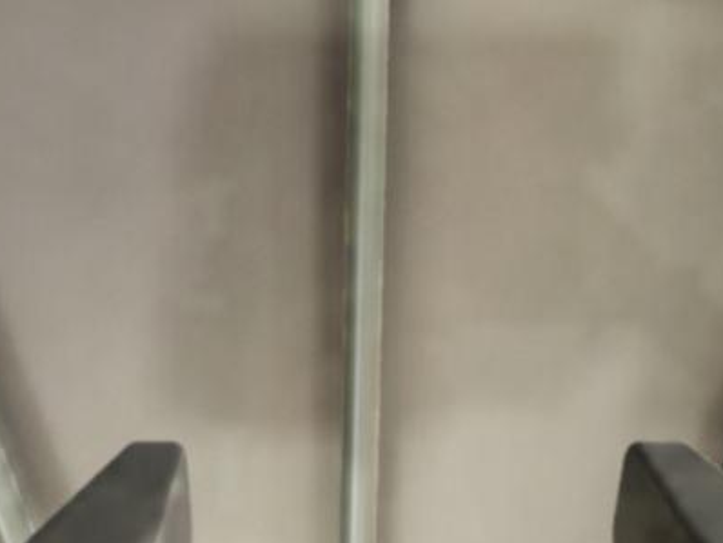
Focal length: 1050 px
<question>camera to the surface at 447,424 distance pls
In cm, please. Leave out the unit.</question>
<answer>18.6</answer>
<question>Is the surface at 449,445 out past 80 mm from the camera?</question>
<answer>Yep.</answer>
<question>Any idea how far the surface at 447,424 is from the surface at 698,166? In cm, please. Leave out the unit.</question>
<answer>6.3</answer>
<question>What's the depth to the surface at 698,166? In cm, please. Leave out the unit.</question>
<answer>18.5</answer>
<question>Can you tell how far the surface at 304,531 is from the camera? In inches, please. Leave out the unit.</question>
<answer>7.3</answer>
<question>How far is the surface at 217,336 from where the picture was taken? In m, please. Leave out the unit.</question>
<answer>0.182</answer>
